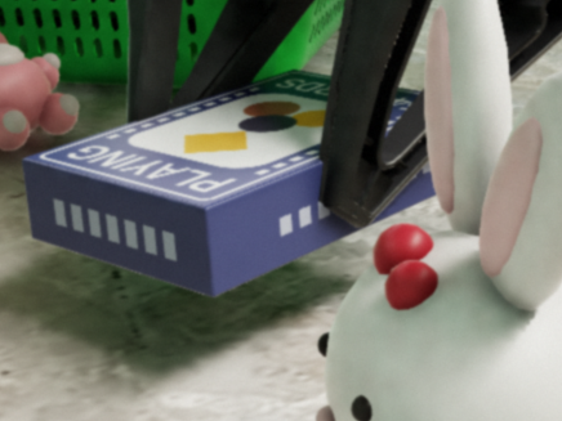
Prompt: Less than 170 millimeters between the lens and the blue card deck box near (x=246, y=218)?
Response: No.

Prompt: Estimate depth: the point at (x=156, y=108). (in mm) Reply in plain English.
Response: 357 millimeters or so.

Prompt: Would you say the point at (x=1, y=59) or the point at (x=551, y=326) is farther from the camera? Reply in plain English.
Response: Farther: the point at (x=1, y=59)

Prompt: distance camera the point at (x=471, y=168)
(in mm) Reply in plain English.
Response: Maybe 155 millimeters.

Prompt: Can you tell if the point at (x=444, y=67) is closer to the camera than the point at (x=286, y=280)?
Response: Yes.

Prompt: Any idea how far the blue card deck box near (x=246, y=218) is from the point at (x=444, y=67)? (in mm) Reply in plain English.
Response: That's roughly 148 millimeters.

